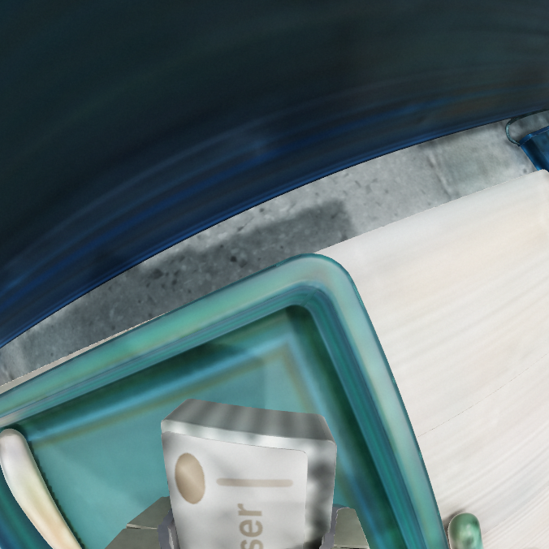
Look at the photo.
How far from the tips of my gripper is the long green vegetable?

It's 7.2 in.

